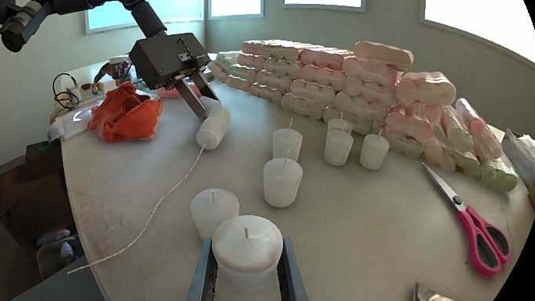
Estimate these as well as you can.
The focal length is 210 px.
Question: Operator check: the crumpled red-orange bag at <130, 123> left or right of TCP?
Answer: Left, as far as I can tell.

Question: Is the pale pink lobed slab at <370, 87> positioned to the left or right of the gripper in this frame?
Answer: It's right for the pale pink lobed slab at <370, 87>.

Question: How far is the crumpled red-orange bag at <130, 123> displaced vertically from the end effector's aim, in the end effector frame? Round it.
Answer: A correction of 1 inch up.

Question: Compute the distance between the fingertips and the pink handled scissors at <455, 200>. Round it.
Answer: Distance is 11 inches.

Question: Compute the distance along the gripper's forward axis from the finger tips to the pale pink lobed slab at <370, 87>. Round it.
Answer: Something like 9 inches.

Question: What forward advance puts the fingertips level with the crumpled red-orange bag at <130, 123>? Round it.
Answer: 8 inches forward.

